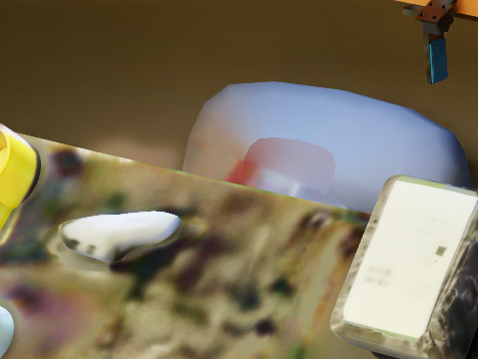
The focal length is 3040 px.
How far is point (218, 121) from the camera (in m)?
4.240
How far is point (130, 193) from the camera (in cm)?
340.8
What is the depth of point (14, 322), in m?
3.428
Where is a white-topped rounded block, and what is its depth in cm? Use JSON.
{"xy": [443, 224], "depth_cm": 301.6}
